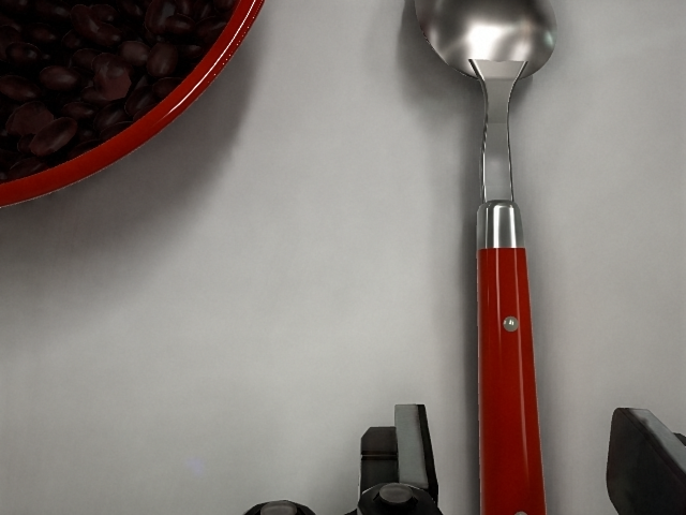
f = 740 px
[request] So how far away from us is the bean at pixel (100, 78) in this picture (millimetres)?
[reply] 201 mm.
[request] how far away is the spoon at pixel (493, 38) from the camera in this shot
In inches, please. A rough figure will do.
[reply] 8 in.
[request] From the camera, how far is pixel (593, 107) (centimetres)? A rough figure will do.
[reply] 23 cm.
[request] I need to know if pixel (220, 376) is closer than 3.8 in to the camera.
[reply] No.
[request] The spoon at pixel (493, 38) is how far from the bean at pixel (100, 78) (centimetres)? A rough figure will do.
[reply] 11 cm.
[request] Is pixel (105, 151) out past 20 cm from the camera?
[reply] No.
